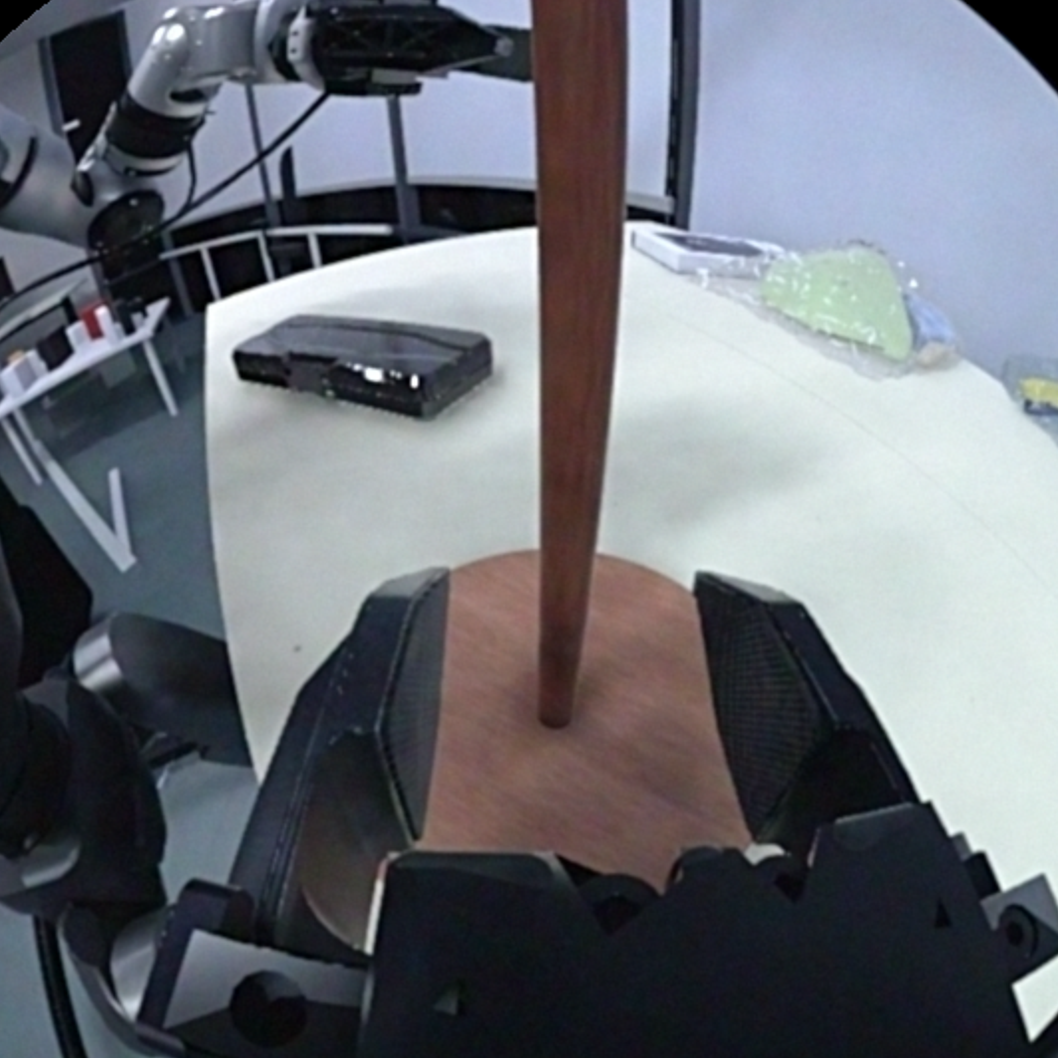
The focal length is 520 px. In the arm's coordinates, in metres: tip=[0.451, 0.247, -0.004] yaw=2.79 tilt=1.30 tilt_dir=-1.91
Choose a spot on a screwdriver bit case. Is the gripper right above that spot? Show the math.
Screwdriver bit case: pixel (430, 362)
Spot straight below the gripper: (559, 721)
Gap right in the picture ≈ -0.062 m
Gap up in the picture ≈ 0.209 m
Picture right, in the arm's axes = (cos(yaw), sin(yaw)) = (cos(2.79), sin(2.79)) = (-0.939, 0.344)
Picture up, in the arm's axes = (-sin(yaw), cos(yaw)) = (-0.344, -0.939)
Move = gap right * picture right + gap up * picture up = -0.062 * (-0.939, 0.344) + 0.209 * (-0.344, -0.939) = (-0.014, -0.218) m
Target = tip + move = (0.451, 0.247) + (-0.014, -0.218) = (0.437, 0.029) m
Length of the move = sqrt((-0.014)^2 + (-0.218)^2) = 0.218 m
Lined up (within 0.02 m)? 0.218 >= 0.02, so no
